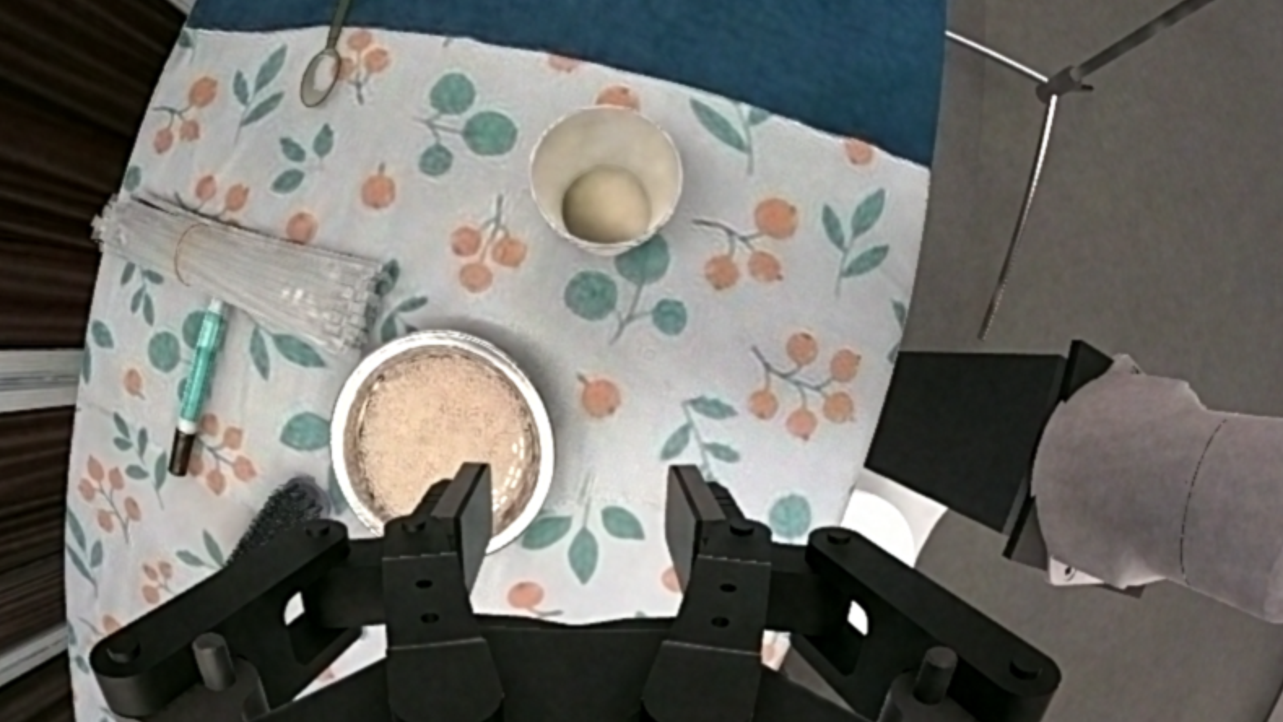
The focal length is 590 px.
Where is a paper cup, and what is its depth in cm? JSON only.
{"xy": [597, 152], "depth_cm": 32.0}
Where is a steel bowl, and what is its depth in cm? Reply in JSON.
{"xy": [524, 506], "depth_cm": 32.0}
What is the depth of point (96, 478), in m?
0.387
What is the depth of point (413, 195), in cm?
36.5
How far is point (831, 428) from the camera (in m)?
0.342
